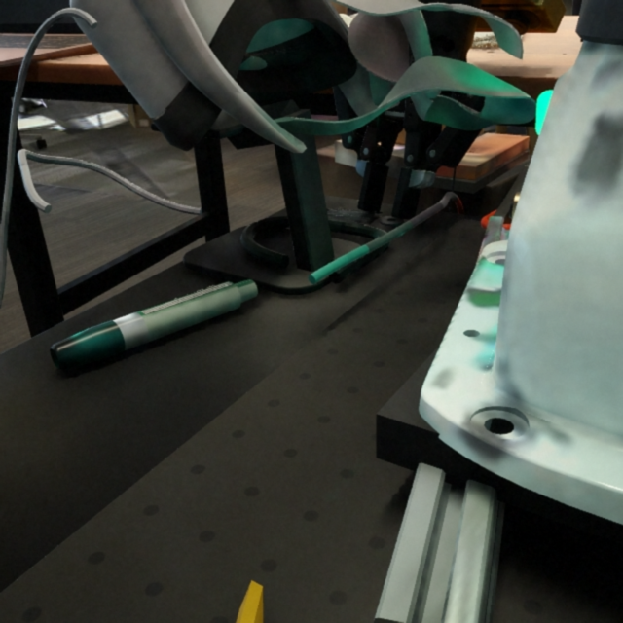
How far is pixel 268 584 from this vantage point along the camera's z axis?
214 mm

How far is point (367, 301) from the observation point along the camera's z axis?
390 mm

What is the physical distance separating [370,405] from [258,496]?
0.071m

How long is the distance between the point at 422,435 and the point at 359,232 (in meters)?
0.303

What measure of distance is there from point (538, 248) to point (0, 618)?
191 mm

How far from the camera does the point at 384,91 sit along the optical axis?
47.8 centimetres

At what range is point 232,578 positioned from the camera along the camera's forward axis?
0.710 ft

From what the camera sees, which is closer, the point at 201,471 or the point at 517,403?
the point at 517,403

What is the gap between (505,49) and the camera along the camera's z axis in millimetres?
333

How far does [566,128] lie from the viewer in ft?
0.718

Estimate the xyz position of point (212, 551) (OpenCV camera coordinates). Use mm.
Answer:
(-32, 78, 227)

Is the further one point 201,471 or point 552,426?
point 201,471

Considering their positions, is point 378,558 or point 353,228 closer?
point 378,558

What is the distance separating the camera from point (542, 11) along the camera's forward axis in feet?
1.689

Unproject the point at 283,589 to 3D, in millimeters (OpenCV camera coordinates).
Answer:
(-8, 85, 212)

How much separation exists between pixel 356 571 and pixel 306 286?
9.12 inches

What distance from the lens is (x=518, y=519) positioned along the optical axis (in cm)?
23.4
